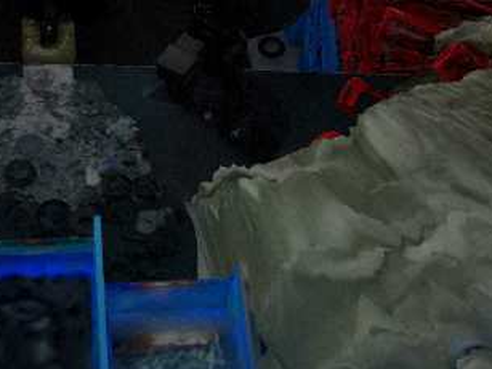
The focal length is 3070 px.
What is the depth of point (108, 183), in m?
4.463
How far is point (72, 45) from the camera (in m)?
4.600
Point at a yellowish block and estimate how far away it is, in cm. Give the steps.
Position in the image: (37, 53)
Edges: (22, 53), (74, 53)
Span in the image = 74 - 22 = 52 px
True span: about 7.8 cm
Distance from the camera = focal length * true span / span in the image = 3070 * 7.8 / 52 = 460.5 cm
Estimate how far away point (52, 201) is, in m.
4.424
